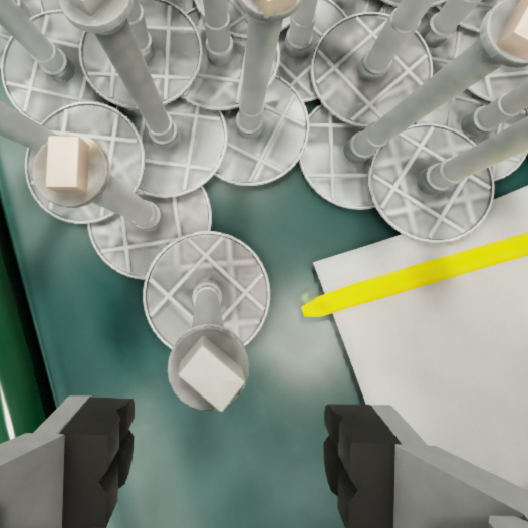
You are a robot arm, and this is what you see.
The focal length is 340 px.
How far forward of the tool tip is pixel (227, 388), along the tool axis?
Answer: About 0.023 m
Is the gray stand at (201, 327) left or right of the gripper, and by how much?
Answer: Left 0.010 m
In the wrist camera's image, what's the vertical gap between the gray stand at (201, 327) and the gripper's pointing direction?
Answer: Up 0.014 m
